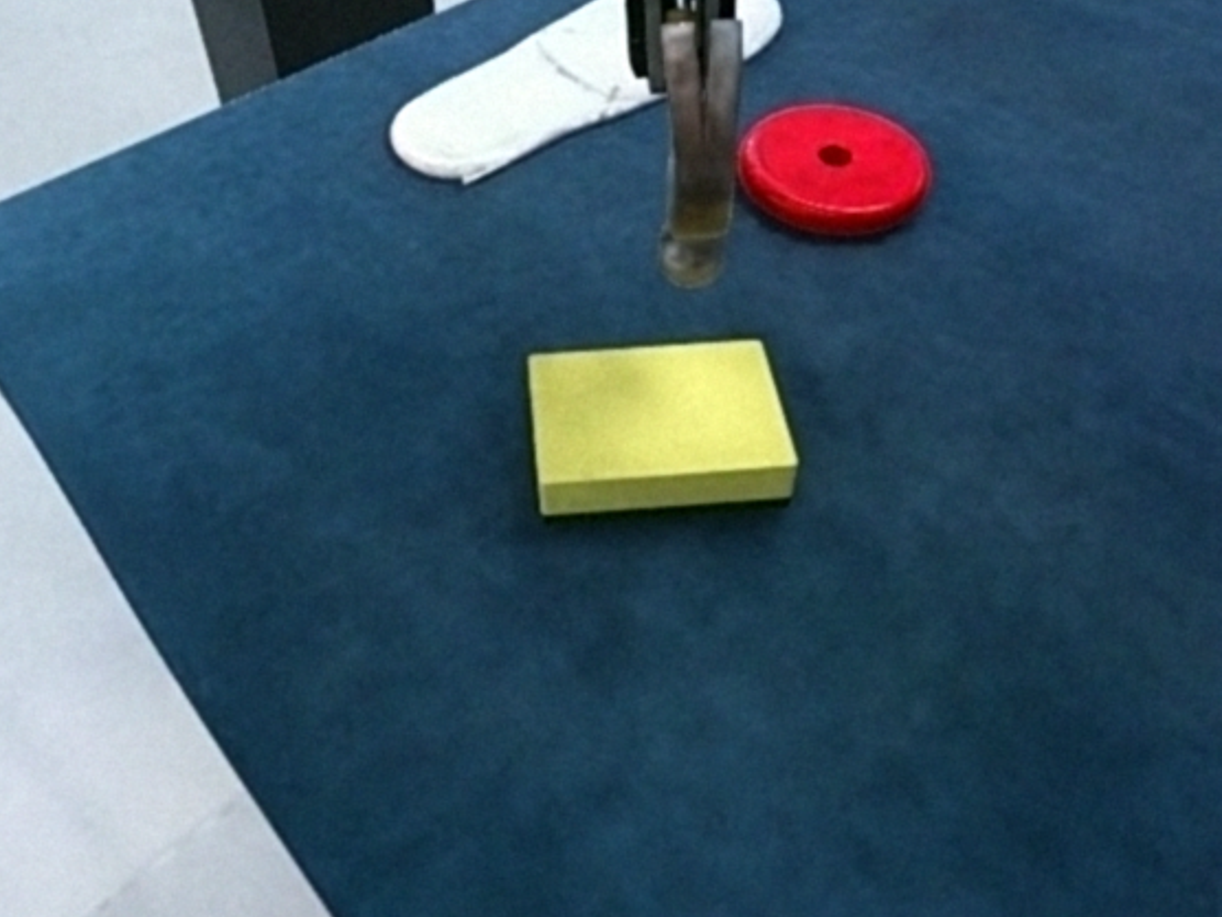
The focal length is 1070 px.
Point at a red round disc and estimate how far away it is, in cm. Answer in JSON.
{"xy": [801, 179], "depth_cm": 53.4}
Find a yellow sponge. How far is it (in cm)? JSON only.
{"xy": [618, 403], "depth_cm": 42.2}
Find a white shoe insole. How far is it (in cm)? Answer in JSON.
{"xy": [513, 122], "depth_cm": 58.5}
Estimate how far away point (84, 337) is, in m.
0.49
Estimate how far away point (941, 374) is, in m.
0.47
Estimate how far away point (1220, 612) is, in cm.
38.5
